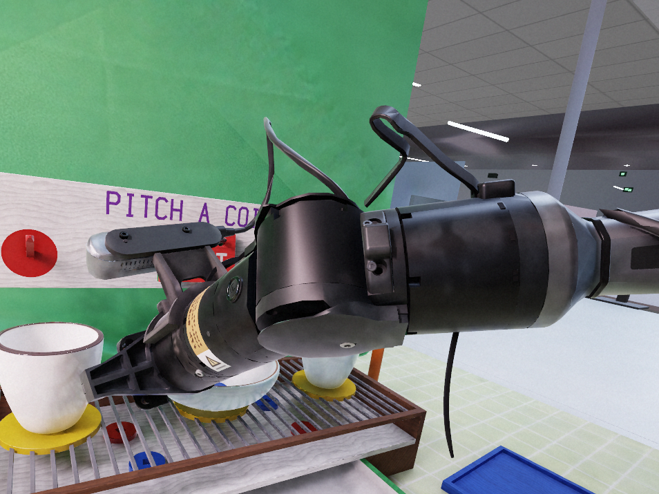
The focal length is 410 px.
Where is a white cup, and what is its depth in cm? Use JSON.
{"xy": [46, 363], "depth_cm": 28.7}
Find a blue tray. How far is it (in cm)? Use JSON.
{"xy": [497, 488], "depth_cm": 43.8}
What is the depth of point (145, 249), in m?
0.260
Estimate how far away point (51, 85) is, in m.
0.448
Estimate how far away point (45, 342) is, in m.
0.349
